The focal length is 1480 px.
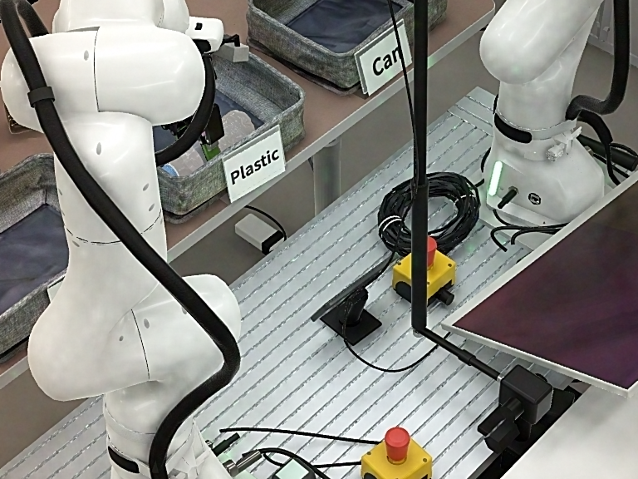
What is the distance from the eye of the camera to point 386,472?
6.530 feet

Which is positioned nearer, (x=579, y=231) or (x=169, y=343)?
(x=169, y=343)

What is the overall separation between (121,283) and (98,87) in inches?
8.72

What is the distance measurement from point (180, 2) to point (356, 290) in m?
0.479

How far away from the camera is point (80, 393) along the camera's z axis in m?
1.737

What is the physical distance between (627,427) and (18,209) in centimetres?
93.7

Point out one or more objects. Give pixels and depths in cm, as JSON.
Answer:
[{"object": "plastic sign", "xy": [242, 164], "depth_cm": 219.7}, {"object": "can sign", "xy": [386, 61], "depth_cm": 238.8}]

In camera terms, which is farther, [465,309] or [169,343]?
[465,309]

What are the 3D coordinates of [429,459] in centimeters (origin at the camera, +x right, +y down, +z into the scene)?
(15.0, 29.7, 200.5)

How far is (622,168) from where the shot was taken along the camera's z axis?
8.073 feet

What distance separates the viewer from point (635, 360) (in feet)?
6.411

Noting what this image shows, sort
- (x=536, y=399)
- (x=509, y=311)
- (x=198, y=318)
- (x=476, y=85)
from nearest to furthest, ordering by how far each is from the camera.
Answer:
1. (x=198, y=318)
2. (x=536, y=399)
3. (x=509, y=311)
4. (x=476, y=85)

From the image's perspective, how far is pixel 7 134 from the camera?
2.339m

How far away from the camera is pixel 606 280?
2.135m

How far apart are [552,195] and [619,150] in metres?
0.179

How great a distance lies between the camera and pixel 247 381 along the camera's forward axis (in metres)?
2.171

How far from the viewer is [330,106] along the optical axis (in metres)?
2.366

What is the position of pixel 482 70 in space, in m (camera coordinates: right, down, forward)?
(0.413, -0.428, 3.748)
